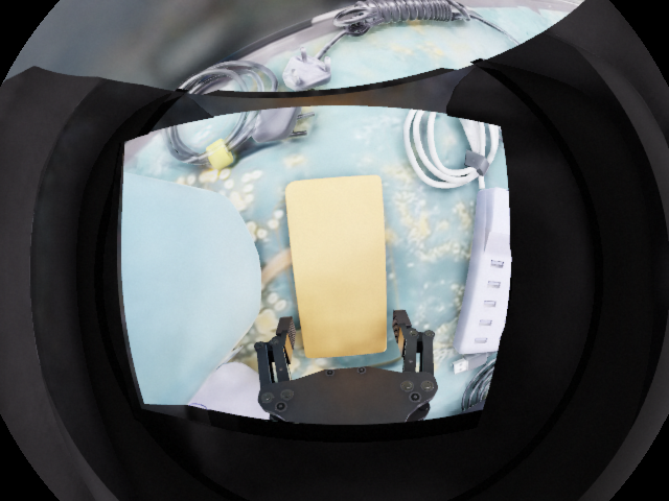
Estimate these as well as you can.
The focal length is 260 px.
the wound power cord at column 305, row 79 z-depth ... 163 mm
depth to point column 439, row 409 ... 207 mm
line length the wound power cord at column 305, row 79 to the white cable coil at column 477, row 136 ... 138 mm
direct distance the yellow rectangular slab at column 319, row 236–point column 474, row 56 ... 228 mm
distance point column 447, row 32 to point column 385, row 343 ... 294 mm
point column 439, row 409 to point column 148, row 34 dist ... 410 mm
point column 186, row 319 / point column 312, row 199 distance ... 121 mm
